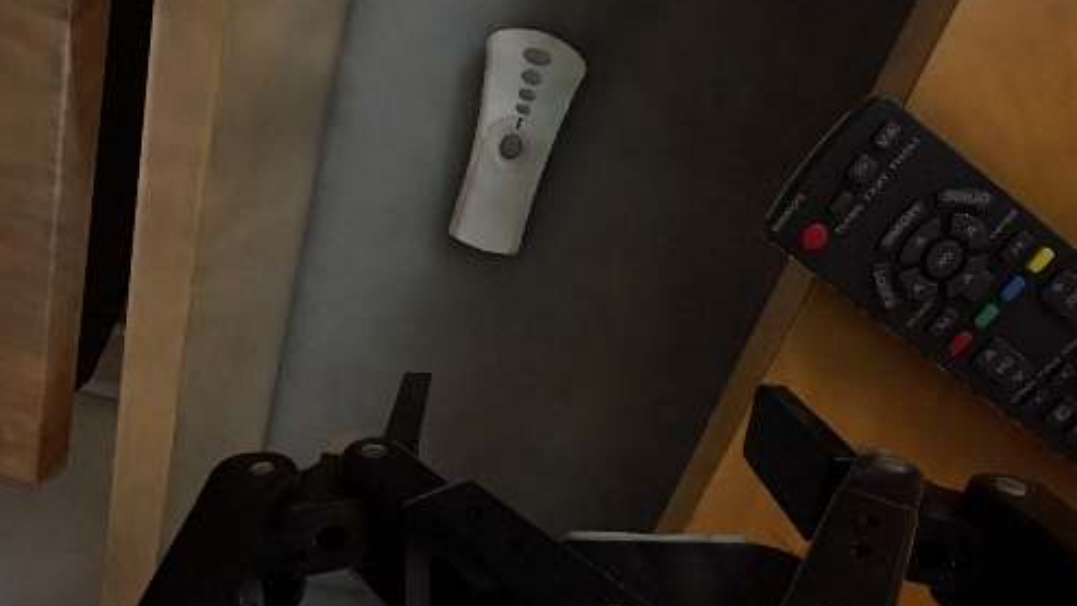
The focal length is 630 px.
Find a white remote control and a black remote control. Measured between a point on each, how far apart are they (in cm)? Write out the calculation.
White remote control: at (504, 151), depth ≈ 38.0 cm
Black remote control: at (912, 201), depth ≈ 18.1 cm
Difference in the image plane ≈ 14.4 cm
Depth difference = 38.0 − 18.1 = 19.9 cm
Total distance = √(difference in the image plane² + depth difference²) = √(14.4² + 19.9²) = 24.6 cm
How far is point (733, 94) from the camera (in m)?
0.401
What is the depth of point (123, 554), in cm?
31.9
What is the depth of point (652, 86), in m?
0.399
